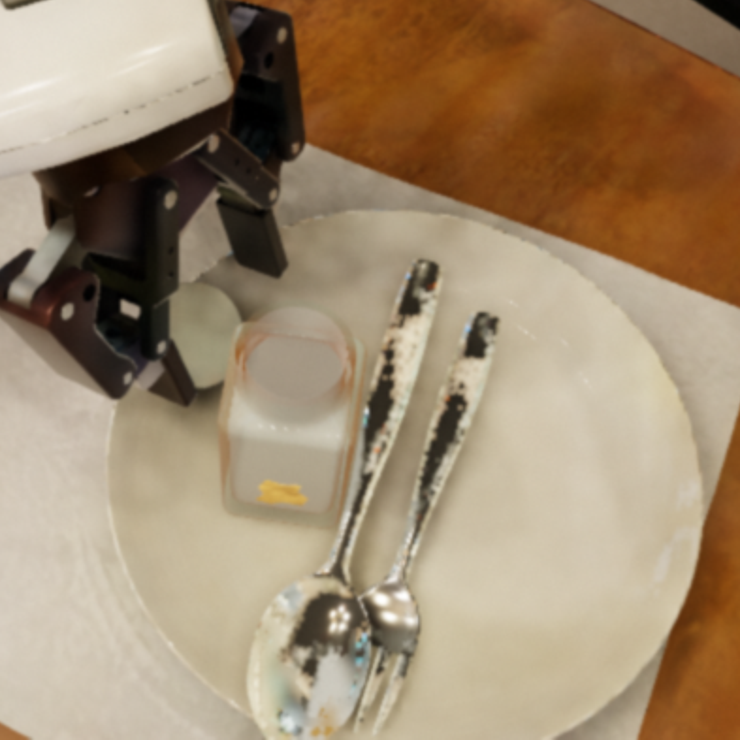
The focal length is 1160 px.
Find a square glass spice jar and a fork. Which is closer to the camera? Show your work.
Square glass spice jar: pixel (305, 445), depth ≈ 36.9 cm
Fork: pixel (450, 432), depth ≈ 44.7 cm
Compare the depths: 36.9 < 44.7
Closer to the camera: square glass spice jar
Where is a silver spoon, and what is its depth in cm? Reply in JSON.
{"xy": [321, 659], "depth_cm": 41.2}
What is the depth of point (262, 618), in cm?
40.9
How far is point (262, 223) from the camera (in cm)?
42.9
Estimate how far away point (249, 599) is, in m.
0.43
